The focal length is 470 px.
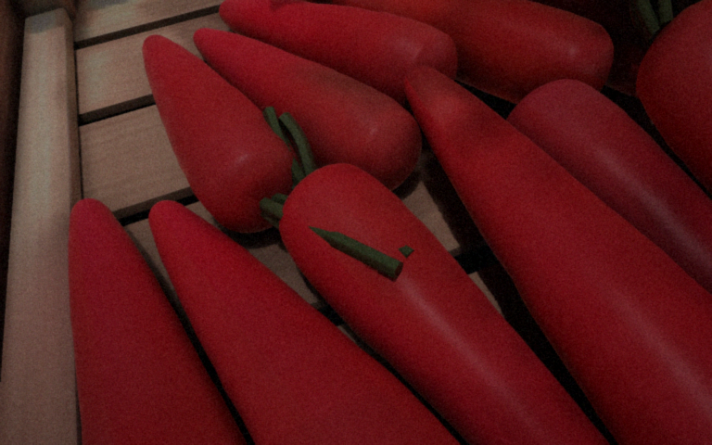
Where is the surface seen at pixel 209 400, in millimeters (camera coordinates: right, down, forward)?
(-36, 44, 116)

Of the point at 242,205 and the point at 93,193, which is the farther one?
the point at 93,193

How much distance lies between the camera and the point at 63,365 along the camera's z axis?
0.142 metres

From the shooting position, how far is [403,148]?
15.9 cm

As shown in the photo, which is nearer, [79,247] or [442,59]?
[79,247]

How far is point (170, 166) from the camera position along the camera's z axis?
20.4cm

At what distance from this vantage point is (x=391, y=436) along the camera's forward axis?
96 millimetres

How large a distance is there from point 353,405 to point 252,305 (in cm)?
4.0

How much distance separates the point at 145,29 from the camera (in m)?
0.282

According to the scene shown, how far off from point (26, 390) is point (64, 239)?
55 mm

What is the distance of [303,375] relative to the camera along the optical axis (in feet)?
0.352

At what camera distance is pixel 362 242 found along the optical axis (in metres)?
0.125

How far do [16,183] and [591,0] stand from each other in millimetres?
250

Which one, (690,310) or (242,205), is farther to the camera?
(242,205)

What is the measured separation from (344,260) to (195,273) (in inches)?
1.79

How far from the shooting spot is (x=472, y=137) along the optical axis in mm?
144

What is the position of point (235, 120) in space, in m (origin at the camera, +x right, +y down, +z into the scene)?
(-0.040, -0.034, 0.155)

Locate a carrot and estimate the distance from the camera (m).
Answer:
[249,336], 0.117 m
